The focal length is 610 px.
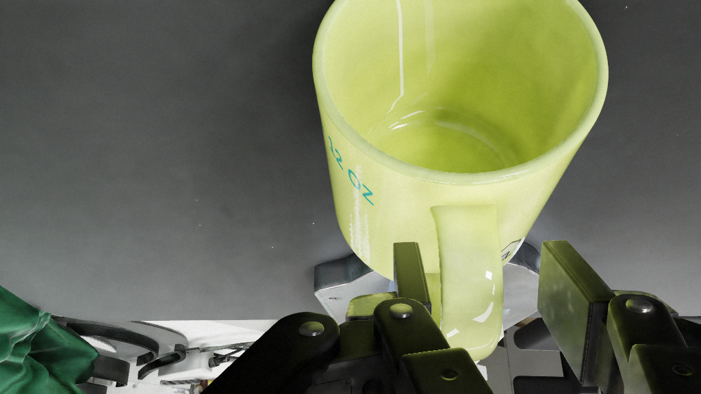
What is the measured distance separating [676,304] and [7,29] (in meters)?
0.559

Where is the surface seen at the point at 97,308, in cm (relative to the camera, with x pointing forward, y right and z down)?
(54.0, -22.5, 9.9)

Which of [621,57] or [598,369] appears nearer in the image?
[598,369]

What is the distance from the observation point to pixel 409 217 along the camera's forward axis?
18.4 cm

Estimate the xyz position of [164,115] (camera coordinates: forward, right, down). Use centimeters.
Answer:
(27.8, -8.5, -3.7)

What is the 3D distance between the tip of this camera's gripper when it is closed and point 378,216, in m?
0.039

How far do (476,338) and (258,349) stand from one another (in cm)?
7.7

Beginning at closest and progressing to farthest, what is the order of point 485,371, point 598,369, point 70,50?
point 598,369 → point 70,50 → point 485,371

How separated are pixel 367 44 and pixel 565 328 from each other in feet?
0.394

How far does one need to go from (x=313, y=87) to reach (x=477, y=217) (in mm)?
118

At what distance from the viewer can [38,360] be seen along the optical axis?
61.1 cm

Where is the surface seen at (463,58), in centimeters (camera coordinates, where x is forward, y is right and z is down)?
(23.7, 4.4, -5.4)

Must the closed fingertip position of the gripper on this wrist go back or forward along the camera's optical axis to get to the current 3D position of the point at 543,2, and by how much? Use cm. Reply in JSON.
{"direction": "forward", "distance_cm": 2.3}

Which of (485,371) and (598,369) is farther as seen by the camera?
(485,371)

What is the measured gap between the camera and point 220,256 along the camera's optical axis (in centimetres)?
43.5

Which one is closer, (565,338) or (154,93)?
(565,338)

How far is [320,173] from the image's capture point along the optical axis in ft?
1.077

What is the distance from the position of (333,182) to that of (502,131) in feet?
0.281

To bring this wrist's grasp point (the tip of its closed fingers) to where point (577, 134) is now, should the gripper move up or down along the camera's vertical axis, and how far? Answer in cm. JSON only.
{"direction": "up", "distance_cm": 3.8}

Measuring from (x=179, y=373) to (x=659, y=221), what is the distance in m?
0.614

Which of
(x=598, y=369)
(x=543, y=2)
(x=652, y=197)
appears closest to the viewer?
(x=598, y=369)

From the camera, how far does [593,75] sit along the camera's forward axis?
0.175 m

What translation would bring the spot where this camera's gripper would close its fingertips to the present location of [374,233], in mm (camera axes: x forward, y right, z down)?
(40, -28, -9)

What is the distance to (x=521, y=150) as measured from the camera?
25.2 centimetres

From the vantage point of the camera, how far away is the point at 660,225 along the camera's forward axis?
0.396 metres

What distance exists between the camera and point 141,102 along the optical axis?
0.269m

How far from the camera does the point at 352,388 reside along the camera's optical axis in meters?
0.119
